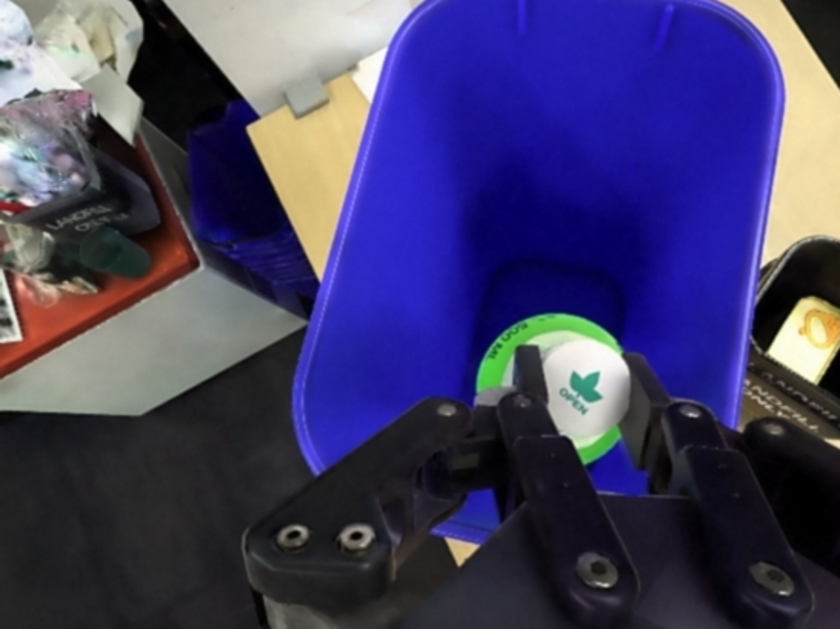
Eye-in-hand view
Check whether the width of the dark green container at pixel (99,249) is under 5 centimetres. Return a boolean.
false
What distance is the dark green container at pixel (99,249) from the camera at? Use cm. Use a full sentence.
Seen from the camera, the dark green container at pixel (99,249) lies at a depth of 88.4 centimetres.
